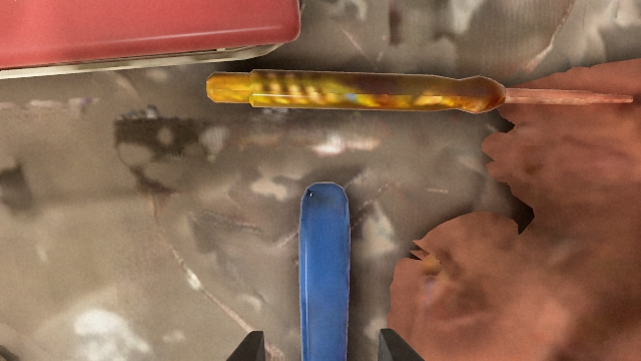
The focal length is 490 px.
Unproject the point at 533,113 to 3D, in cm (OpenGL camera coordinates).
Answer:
(6.5, 2.0, -15.0)

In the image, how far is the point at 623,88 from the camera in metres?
0.15

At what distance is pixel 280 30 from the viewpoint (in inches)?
3.93

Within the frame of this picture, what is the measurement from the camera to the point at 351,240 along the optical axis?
16.0 cm

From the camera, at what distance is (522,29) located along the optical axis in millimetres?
151

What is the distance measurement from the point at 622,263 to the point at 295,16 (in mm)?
114

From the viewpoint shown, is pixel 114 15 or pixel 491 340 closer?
pixel 114 15

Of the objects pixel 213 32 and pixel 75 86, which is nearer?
pixel 213 32

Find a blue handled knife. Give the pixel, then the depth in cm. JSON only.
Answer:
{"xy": [322, 307], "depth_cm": 15.3}

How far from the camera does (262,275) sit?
160mm

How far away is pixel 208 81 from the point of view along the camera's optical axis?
0.451 feet

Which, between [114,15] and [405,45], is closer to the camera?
[114,15]

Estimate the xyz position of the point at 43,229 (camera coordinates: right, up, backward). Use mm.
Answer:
(-85, -15, -150)

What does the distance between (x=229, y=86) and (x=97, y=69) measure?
4.1 centimetres

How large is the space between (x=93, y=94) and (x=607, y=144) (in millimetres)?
154

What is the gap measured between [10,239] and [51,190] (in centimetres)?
2.0

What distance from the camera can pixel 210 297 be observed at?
0.16m

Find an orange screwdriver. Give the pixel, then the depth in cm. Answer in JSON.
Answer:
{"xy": [326, 93], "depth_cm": 13.9}

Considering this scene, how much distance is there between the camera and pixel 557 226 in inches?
5.66
